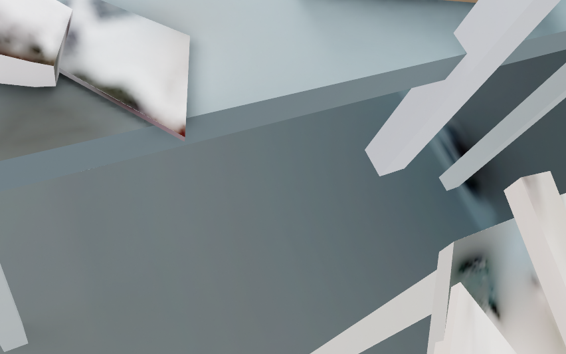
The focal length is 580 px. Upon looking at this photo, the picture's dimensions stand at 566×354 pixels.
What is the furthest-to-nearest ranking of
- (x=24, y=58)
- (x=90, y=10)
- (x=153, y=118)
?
(x=90, y=10), (x=153, y=118), (x=24, y=58)

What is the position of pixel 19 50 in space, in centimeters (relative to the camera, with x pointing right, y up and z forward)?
(-17.0, 8.2, 37.6)

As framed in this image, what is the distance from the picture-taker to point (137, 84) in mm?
418

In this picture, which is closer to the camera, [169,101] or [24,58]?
[24,58]

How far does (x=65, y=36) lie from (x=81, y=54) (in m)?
0.016

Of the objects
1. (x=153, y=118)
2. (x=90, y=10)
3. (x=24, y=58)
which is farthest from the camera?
(x=90, y=10)

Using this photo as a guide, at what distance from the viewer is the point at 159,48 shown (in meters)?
0.438

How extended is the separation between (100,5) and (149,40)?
0.150 feet

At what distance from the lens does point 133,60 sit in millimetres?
427

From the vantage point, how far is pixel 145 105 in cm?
41.1

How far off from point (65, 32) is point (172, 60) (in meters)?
0.077

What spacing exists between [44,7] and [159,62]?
8.7 centimetres

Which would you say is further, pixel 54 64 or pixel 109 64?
pixel 109 64

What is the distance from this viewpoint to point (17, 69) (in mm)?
381

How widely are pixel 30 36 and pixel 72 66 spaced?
33 millimetres

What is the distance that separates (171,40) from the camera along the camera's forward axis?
445 millimetres

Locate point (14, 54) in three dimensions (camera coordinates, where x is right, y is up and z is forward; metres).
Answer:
(-0.172, 0.078, 0.372)

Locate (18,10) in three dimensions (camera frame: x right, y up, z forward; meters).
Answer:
(-0.181, 0.114, 0.398)

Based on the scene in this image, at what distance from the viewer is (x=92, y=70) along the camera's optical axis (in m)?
0.412

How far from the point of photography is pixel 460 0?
579 millimetres

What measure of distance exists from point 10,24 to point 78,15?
56 millimetres

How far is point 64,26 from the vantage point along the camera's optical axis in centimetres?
41.0

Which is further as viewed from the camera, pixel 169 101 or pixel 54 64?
pixel 169 101
